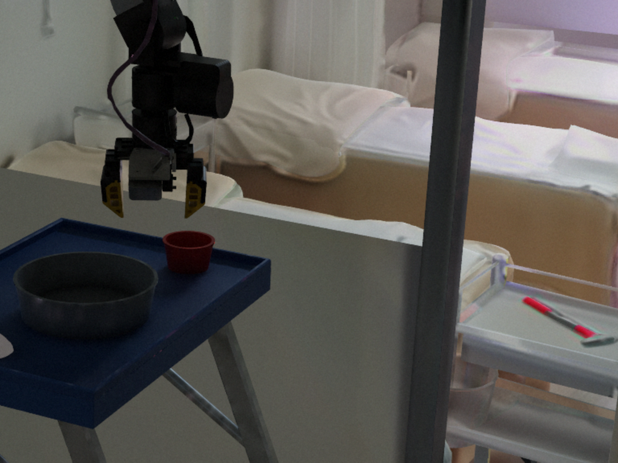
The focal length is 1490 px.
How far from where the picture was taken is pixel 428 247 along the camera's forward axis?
7.250 ft

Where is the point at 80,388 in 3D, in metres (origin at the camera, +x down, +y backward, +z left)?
(0.175, -1.659, 0.254)

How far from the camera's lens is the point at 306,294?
2.36 metres

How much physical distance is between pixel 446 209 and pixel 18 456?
0.99 metres

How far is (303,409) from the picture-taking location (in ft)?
7.96

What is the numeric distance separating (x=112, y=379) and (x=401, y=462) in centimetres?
81.1

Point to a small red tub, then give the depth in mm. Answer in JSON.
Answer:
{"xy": [187, 244], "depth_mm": 2076}

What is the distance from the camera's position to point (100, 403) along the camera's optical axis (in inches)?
65.86

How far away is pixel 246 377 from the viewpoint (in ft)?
6.67

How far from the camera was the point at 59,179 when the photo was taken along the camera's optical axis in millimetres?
2481

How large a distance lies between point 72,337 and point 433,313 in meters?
0.64

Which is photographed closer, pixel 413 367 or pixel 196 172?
pixel 196 172

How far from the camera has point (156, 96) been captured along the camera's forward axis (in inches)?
74.09

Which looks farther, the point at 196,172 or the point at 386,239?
the point at 386,239

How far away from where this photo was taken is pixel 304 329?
2.38 metres

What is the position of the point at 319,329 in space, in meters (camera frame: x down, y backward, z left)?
(0.155, -2.369, -0.017)

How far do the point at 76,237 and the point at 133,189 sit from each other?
1.062 ft

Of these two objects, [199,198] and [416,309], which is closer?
[199,198]

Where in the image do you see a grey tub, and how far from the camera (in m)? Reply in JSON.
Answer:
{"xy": [85, 286], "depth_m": 1.957}
